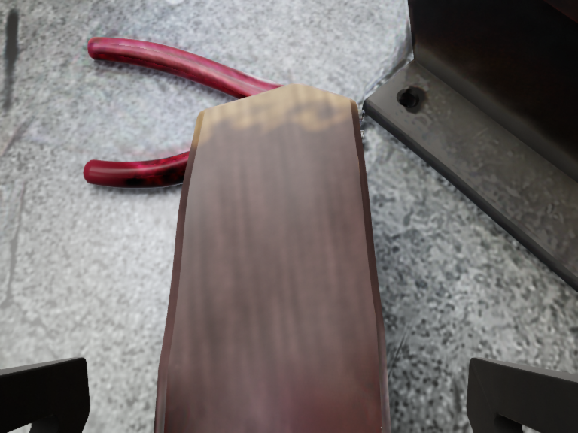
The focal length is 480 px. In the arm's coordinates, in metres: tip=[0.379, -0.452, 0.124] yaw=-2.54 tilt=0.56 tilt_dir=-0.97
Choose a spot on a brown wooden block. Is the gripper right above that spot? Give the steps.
Brown wooden block: at (249, 255)
Where the gripper would land: (279, 387)
Offset right in the image ≈ -0.010 m
Offset up in the image ≈ 0.040 m
Image right, in the arm's axes = (cos(yaw), sin(yaw)) = (cos(-2.54), sin(-2.54)) = (-0.824, -0.566)
Image up, in the arm's axes = (-sin(yaw), cos(yaw)) = (0.566, -0.824)
Move = offset right · image right + offset up · image up = -0.010 · (-0.824, -0.566) + 0.040 · (0.566, -0.824) = (0.031, -0.027) m
Target = tip + move = (0.379, -0.452) + (0.031, -0.027) = (0.410, -0.479) m
Distance to move = √(0.031² + (-0.027)²) = 0.041 m
Lined up (within 0.02 m)? 0.041 ≥ 0.02, so no
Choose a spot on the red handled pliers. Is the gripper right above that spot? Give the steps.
Red handled pliers: at (150, 50)
Where the gripper would land: (279, 387)
Offset right in the image ≈ -0.073 m
Offset up in the image ≈ 0.175 m
Image right, in the arm's axes = (cos(yaw), sin(yaw)) = (cos(-2.54), sin(-2.54)) = (-0.824, -0.566)
Image up, in the arm's axes = (-sin(yaw), cos(yaw)) = (0.566, -0.824)
Move = offset right · image right + offset up · image up = -0.073 · (-0.824, -0.566) + 0.175 · (0.566, -0.824) = (0.159, -0.103) m
Target = tip + move = (0.379, -0.452) + (0.159, -0.103) = (0.538, -0.555) m
Distance to move = √(0.159² + (-0.103)²) = 0.189 m
Lined up (within 0.02 m)? 0.189 ≥ 0.02, so no
